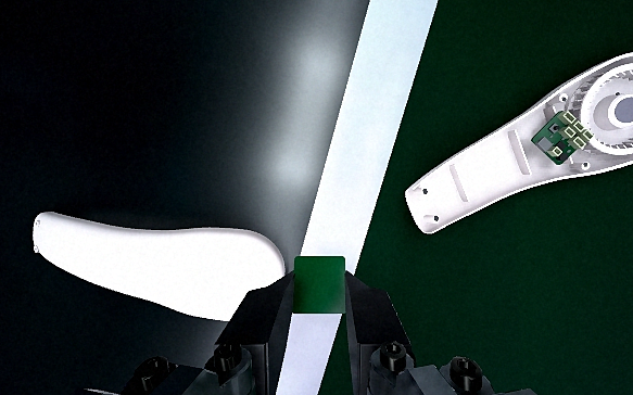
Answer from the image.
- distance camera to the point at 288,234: 17.9 cm.
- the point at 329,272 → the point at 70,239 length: 16.7 cm.
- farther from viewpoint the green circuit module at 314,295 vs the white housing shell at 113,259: The white housing shell.
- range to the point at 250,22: 16.2 cm.
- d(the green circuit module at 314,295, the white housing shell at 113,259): 13.1 cm.
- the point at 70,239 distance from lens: 16.3 cm.
